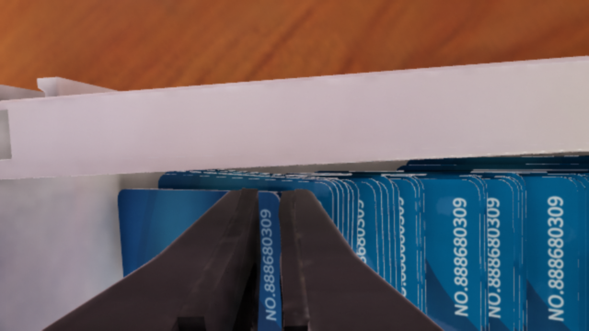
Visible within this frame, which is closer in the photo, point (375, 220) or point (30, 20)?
point (375, 220)

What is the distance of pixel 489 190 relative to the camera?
107 millimetres

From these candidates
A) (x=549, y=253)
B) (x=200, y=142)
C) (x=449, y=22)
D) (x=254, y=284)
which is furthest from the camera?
(x=449, y=22)

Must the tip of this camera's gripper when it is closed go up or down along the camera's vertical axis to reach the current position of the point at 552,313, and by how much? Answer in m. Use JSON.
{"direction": "down", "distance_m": 0.022}

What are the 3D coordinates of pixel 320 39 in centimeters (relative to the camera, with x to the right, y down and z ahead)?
(0.7, -3.5, 13.3)

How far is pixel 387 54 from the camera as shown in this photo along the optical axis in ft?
0.428

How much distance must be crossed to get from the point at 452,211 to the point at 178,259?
0.071 metres

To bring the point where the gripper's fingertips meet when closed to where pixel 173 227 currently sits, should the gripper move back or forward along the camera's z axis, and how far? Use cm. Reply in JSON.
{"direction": "forward", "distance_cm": 3.4}

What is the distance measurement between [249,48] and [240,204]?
68mm

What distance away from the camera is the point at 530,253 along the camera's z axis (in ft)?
0.349

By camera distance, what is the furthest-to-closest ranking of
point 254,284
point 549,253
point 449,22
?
point 449,22
point 549,253
point 254,284

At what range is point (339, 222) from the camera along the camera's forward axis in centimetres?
11.3

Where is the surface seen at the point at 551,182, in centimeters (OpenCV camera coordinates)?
(5.5, 0.4, 10.3)

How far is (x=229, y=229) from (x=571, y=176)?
76mm

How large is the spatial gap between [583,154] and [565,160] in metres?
0.017

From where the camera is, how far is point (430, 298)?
11.4 centimetres

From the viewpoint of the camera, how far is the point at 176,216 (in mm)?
128

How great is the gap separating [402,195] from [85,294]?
0.083 metres

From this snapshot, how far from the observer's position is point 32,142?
0.061 meters

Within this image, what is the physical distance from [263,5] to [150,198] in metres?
0.062

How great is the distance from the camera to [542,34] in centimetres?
12.5

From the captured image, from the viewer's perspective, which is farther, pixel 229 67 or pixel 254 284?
pixel 229 67

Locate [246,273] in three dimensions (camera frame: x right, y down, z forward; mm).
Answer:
(-7, 17, 74)

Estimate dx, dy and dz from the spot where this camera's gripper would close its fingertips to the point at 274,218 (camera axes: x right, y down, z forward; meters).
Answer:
(0.000, 0.002, 0.018)

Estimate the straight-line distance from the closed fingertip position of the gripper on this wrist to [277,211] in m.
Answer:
0.018

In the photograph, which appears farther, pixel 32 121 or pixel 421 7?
pixel 421 7

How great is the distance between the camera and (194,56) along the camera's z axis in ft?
0.454
